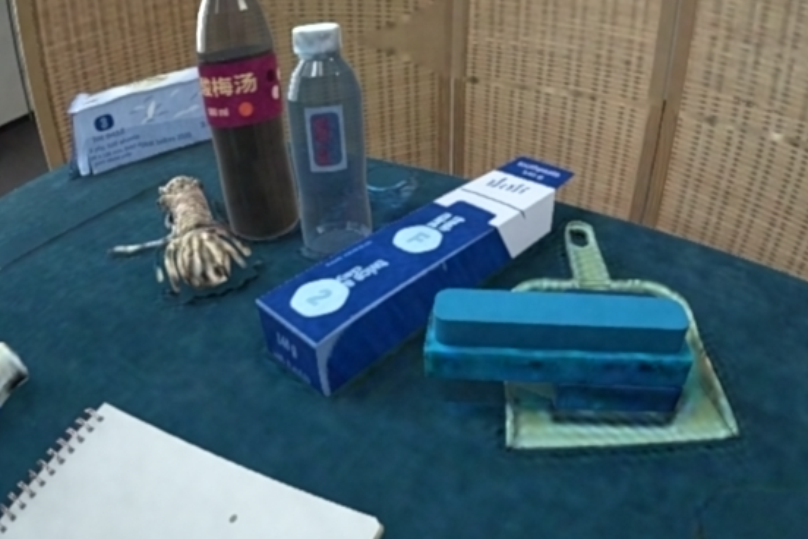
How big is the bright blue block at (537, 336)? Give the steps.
Real size ~ 13.1 cm
Endpoints: (427, 332), (687, 343)
Size in the image = sqrt((687 - 427)**2 + (343 - 332)**2) = 260 px
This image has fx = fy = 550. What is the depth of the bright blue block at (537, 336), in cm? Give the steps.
Depth = focal length * real size / size in the image = 550 * 13.1 / 260 = 27.7 cm
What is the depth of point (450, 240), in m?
0.354
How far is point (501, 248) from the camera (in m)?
0.390
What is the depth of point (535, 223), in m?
0.419
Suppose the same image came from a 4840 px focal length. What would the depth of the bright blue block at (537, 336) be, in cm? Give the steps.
Depth = focal length * real size / size in the image = 4840 * 13.1 / 260 = 243.9 cm
